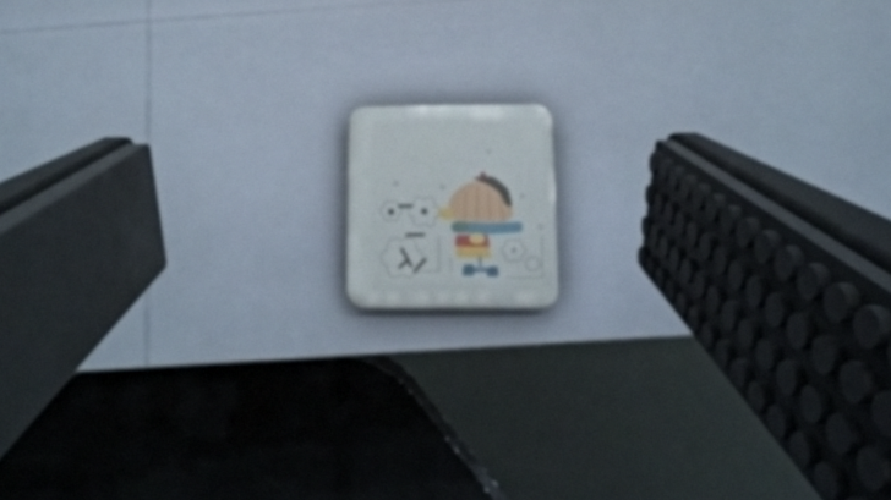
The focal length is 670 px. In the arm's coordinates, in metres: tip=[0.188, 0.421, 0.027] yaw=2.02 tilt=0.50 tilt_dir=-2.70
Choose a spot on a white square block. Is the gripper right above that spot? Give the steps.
White square block: at (425, 186)
Where the gripper would land: (403, 237)
Error right in the image ≈ 0.006 m
Error up in the image ≈ 0.015 m
Image right, in the arm's axes = (cos(yaw), sin(yaw)) = (cos(2.02), sin(2.02)) = (-0.434, 0.901)
Image up, in the arm's axes = (-sin(yaw), cos(yaw)) = (-0.901, -0.434)
Move = error right × image right + error up × image up = 0.006 × (-0.434, 0.901) + 0.015 × (-0.901, -0.434) = (-0.016, -0.001) m
New position = tip + move = (0.188, 0.421) + (-0.016, -0.001) = (0.172, 0.420) m
Distance to move = √((-0.016)² + (-0.001)²) = 0.016 m
Lined up (within 0.02 m)? 0.016 < 0.02, so yes
